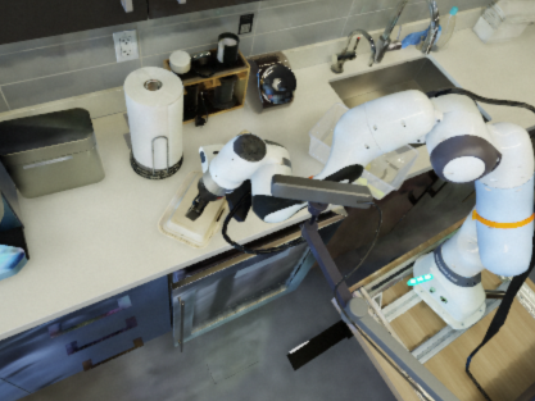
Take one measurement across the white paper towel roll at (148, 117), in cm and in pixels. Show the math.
Real span ≈ 14.1 cm
Endpoints: (128, 117), (182, 117)
Span in pixels = 182 - 128 = 54 px
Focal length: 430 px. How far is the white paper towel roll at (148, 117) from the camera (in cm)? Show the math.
Depth = focal length × real span / span in pixels = 430 × 14.1 / 54 = 112.3 cm
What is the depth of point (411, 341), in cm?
119.3
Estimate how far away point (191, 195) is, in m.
1.231
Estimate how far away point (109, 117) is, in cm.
144.5
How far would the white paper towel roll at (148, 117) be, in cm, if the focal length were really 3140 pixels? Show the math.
Depth = focal length × real span / span in pixels = 3140 × 14.1 / 54 = 819.9 cm
